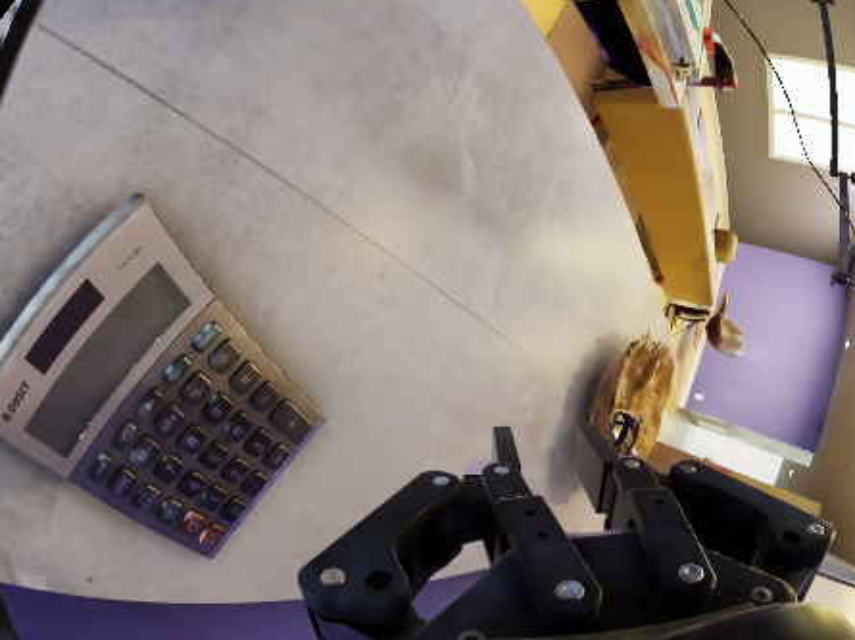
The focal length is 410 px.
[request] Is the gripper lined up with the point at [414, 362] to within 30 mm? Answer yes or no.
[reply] No
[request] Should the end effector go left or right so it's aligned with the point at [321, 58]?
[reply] Left
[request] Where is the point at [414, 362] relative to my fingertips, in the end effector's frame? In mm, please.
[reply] Left: 65 mm / up: 17 mm / forward: 85 mm
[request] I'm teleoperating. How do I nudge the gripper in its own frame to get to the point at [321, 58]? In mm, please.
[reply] Left: 98 mm / up: 176 mm / forward: 15 mm
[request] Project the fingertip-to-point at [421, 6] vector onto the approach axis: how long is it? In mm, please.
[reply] Around 50 mm
